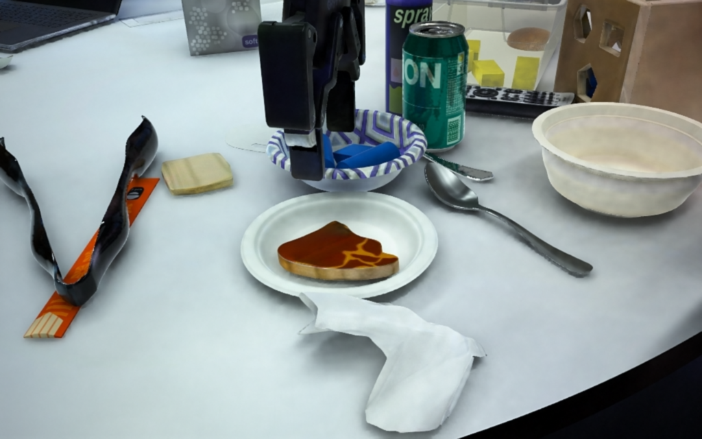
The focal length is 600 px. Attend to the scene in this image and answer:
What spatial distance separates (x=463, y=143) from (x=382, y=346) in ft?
1.18

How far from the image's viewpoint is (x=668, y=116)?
0.55 meters

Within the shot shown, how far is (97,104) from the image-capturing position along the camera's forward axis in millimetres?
773

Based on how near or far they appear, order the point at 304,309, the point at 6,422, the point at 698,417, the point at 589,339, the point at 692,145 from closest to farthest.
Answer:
1. the point at 6,422
2. the point at 589,339
3. the point at 304,309
4. the point at 692,145
5. the point at 698,417

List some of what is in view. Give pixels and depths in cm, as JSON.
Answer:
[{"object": "spoon", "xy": [442, 182], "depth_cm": 55.1}, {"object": "white bowl", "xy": [603, 179], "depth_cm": 47.3}, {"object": "metal utensil", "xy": [468, 175], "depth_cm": 58.0}, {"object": "crumpled white tissue", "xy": [417, 394], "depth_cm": 33.3}, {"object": "toy steak", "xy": [357, 258], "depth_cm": 44.3}, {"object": "wooden square", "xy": [200, 167], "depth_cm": 59.7}]

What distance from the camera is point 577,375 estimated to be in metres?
0.36

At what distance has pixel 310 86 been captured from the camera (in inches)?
13.07

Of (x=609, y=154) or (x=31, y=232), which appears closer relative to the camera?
(x=31, y=232)

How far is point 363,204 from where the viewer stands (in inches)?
20.50

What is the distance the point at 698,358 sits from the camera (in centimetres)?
138.6

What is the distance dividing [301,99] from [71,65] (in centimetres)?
72.8

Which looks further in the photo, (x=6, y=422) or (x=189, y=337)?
(x=189, y=337)

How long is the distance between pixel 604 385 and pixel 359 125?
36.3 centimetres

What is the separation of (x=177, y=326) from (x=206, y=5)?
642mm

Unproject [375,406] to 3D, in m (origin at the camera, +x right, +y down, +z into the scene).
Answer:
(0.014, 0.105, 0.336)

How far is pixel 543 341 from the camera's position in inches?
15.36

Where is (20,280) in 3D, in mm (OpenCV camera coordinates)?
(-253, 46, 459)

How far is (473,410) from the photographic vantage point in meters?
0.34
